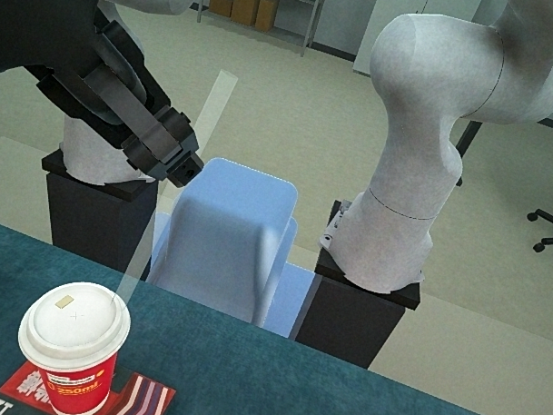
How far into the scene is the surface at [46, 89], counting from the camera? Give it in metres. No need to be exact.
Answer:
About 0.15 m.
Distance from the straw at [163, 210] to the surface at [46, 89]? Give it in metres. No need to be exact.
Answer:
0.12 m or so.
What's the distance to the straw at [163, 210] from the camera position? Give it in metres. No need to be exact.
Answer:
Estimated at 0.26 m.
